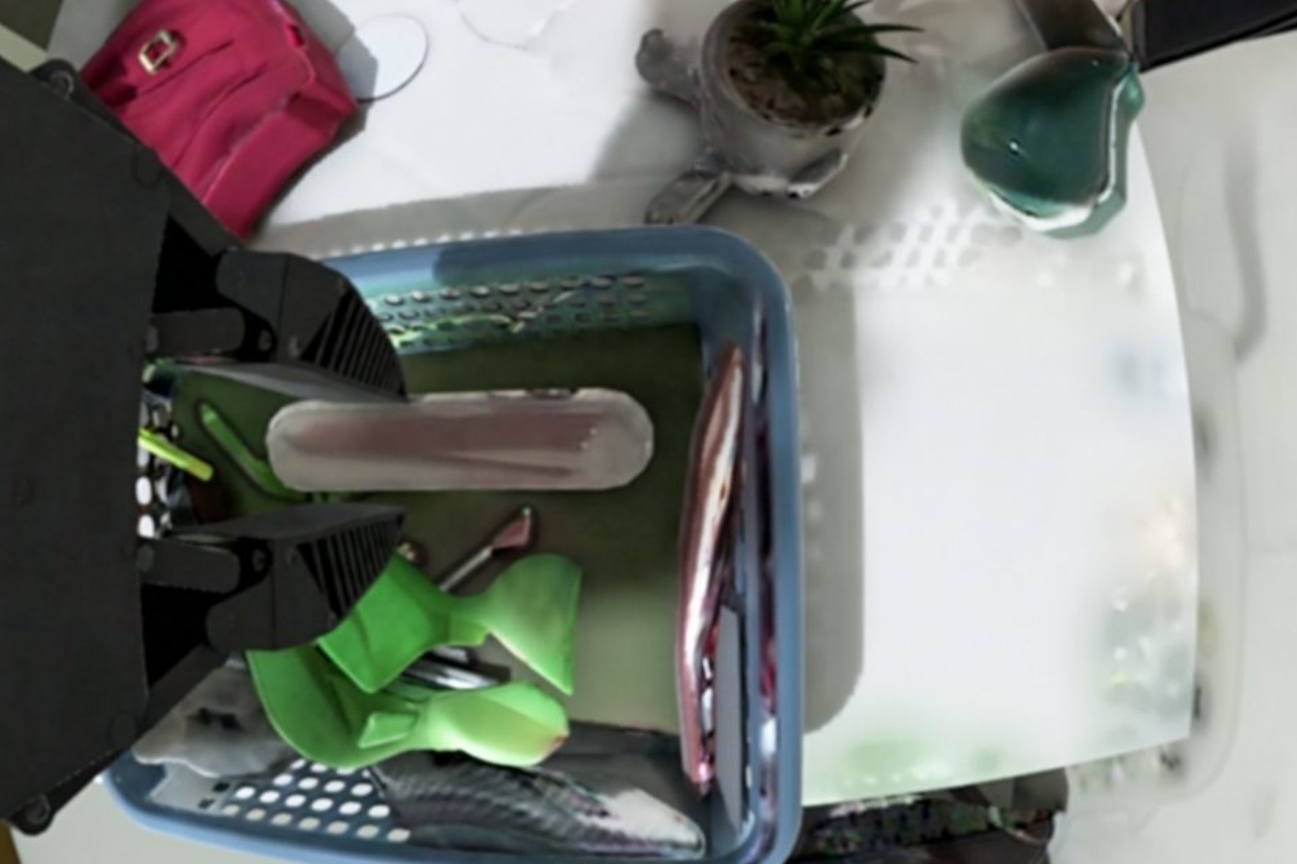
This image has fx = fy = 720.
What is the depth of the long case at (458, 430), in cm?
25.2
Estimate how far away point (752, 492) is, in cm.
21.7
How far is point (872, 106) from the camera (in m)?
0.211
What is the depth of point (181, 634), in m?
0.104
